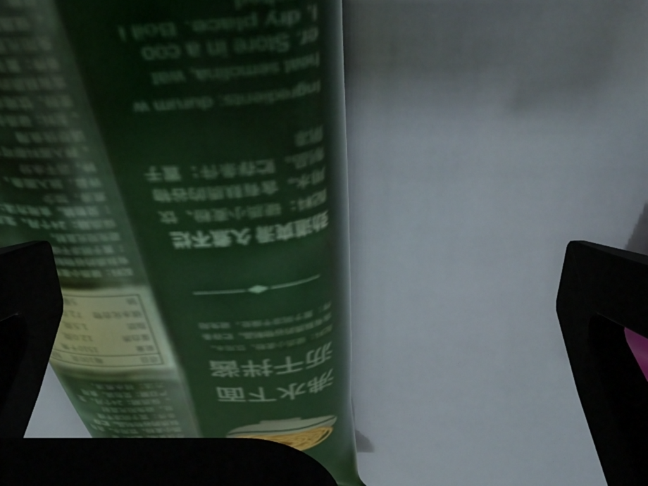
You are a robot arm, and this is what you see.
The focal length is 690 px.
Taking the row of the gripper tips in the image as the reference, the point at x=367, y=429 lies below it.
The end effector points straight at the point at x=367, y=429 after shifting 2 cm to the right and 12 cm down.
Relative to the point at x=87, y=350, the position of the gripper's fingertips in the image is higher.
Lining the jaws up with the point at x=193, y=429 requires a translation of 4 cm to the left and 8 cm down.
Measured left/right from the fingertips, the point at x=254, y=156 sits 1 cm to the left.
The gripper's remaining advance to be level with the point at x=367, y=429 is 8 cm.
